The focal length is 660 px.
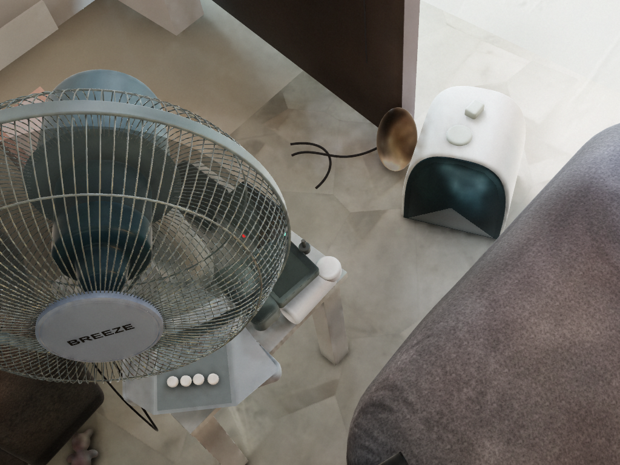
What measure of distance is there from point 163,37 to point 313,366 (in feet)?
3.566

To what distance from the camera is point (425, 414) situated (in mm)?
664

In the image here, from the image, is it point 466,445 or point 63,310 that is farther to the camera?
point 466,445

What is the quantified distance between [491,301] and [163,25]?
148.2 cm

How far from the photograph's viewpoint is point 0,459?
1.113 meters

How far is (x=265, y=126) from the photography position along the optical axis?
5.448 ft

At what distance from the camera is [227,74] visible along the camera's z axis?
69.76 inches

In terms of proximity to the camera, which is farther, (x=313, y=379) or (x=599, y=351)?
(x=313, y=379)

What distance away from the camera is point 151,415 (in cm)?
129.5

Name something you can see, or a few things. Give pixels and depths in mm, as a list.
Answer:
- small pink toy [83,443]: 1252 mm

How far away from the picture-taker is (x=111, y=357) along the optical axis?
583mm

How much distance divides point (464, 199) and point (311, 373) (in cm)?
45.9

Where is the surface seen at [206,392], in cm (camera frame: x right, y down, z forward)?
(-14.3, 22.0, 90.7)

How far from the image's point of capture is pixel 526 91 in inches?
64.35

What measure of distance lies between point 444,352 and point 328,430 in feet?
1.999

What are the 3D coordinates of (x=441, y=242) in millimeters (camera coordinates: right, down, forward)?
(286, 22, 1434)

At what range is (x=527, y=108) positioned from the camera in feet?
5.269

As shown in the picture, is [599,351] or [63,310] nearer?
[63,310]
